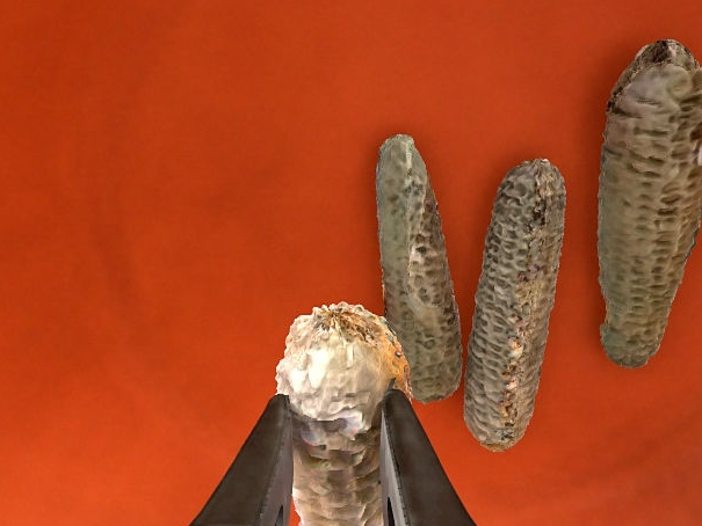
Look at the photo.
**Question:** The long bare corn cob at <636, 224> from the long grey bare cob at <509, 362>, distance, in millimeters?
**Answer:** Estimated: 66 mm.

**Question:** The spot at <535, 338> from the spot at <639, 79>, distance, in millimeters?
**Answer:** Estimated: 93 mm.

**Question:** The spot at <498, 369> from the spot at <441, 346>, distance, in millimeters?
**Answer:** Estimated: 24 mm.

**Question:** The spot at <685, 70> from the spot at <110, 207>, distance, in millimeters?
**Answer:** Estimated: 203 mm.

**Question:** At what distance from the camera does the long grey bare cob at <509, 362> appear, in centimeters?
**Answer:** Roughly 18.2 cm from the viewpoint.

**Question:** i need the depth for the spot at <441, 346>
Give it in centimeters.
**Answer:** It's roughly 18.2 cm from the lens.

